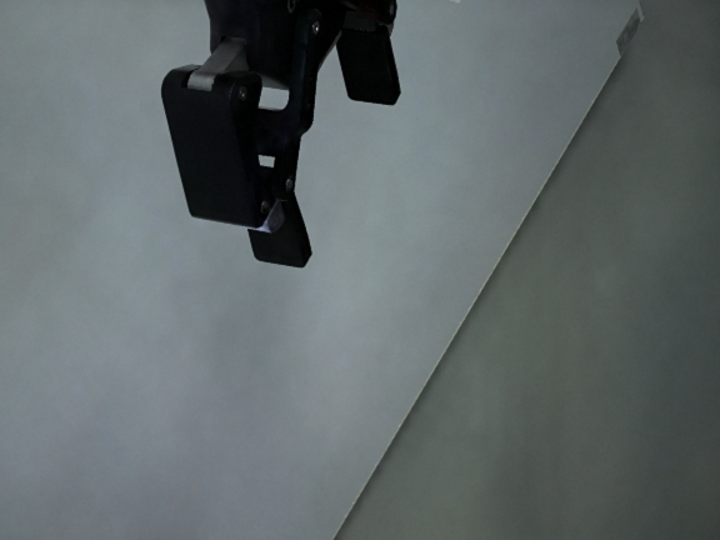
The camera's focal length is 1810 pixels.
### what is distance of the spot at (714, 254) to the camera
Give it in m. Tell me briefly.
Estimated at 1.61 m.

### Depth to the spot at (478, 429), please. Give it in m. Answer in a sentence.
That's 1.25 m.

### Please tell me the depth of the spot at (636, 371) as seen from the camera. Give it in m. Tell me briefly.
Depth: 1.48 m.

